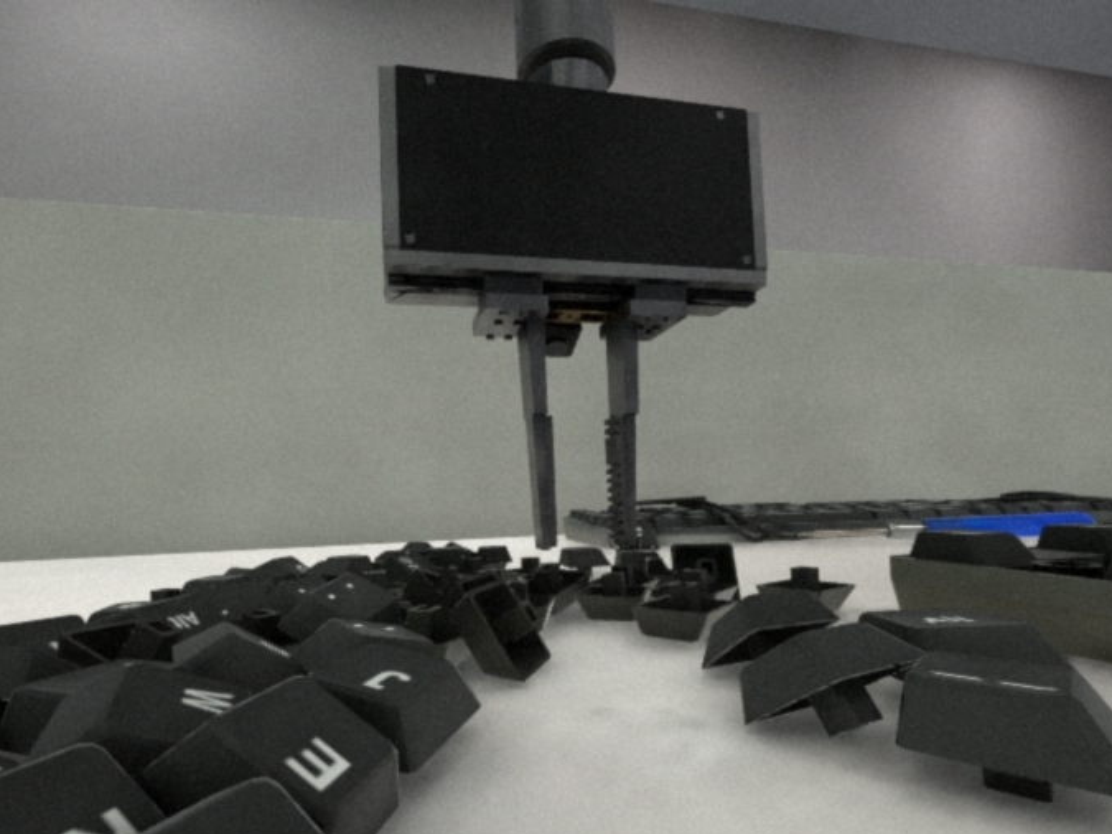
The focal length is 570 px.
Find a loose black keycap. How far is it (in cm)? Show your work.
Pixel: (491, 635)
Edge pixels: (477, 588), (530, 677)
Size in pixels = sqrt((530 - 477)**2 + (677 - 588)**2) = 104 px
Real size ~ 1.8 cm
Depth = focal length * real size / size in pixels = 570 * 1.8 / 104 = 9.9 cm
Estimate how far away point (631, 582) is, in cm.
17.3
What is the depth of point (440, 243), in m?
0.216
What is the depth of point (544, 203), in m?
0.225
